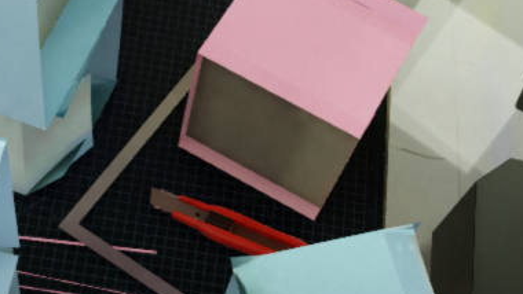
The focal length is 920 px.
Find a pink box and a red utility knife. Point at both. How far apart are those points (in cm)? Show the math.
Pink box: at (288, 122), depth ≈ 80.9 cm
Red utility knife: at (240, 225), depth ≈ 87.1 cm
Offset across the image ≈ 9.6 cm
Depth offset = 87.1 − 80.9 = 6.2 cm
Distance = √(offset across the image² + depth offset²) = √(9.6² + 6.2²) = 11.4 cm
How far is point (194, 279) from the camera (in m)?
0.854
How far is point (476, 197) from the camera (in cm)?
157.0
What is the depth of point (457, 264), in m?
1.594
